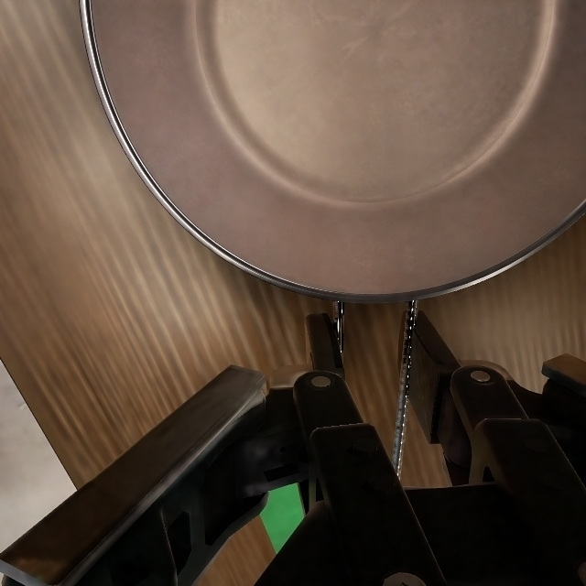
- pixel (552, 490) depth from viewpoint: 3.4 inches.
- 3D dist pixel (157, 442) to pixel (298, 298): 3.5 inches.
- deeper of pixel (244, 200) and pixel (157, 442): Pixel (244, 200).
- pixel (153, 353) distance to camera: 7.2 inches.
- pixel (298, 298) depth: 7.0 inches.
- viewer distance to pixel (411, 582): 2.8 inches.
